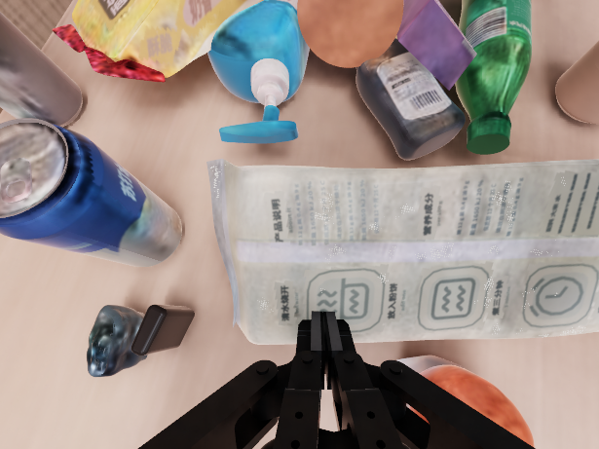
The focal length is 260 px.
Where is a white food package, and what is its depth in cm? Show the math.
Location: (462, 264)
Opposite edges: (444, 166), (445, 338)
Span in the image = sqrt((445 - 444)^2 + (338 - 166)^2) = 172 px
Physical span ≈ 9.7 cm
Distance = focal length * physical span / span in the image = 260 * 9.7 / 172 = 14.7 cm
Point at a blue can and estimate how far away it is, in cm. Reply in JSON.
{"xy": [63, 168], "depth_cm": 13.0}
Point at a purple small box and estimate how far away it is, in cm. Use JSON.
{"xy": [437, 43], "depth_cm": 22.1}
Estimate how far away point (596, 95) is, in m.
0.239
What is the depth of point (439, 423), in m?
0.087
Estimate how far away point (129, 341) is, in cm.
19.2
